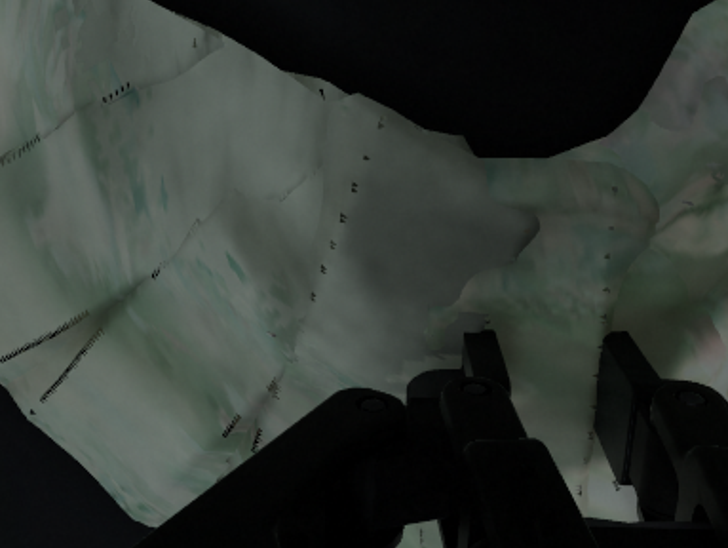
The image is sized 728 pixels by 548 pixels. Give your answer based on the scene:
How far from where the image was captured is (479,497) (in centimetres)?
9.2

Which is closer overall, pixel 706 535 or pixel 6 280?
pixel 706 535

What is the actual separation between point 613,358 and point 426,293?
0.04 metres

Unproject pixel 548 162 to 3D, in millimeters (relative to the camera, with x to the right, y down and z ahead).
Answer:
(40, -24, 151)

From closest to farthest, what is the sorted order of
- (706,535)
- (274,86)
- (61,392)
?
(706,535)
(274,86)
(61,392)

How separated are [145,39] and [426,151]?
64 mm

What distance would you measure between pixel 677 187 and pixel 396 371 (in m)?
0.07

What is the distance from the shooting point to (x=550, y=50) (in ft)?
0.53

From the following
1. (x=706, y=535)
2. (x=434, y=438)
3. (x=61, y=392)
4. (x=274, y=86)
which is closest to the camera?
(x=706, y=535)

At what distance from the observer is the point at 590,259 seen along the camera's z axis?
14.8cm

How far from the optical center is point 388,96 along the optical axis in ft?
0.54

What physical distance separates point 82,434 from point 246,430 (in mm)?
42

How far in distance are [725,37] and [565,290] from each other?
6.3 cm

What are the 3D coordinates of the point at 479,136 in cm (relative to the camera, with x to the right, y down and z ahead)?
(2.8, -3.3, 16.7)

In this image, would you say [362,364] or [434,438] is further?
[362,364]

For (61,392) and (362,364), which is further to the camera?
(61,392)

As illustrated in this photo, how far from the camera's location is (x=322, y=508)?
10.2cm

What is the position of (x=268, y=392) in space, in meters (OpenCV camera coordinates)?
(-0.023, 0.029, 0.171)

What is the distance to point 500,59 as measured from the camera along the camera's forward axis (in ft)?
0.53

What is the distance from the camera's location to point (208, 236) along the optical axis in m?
0.16

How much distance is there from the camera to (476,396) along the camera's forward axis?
12.0 centimetres

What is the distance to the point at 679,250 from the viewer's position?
0.504 feet

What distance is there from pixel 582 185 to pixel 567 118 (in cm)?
2.9
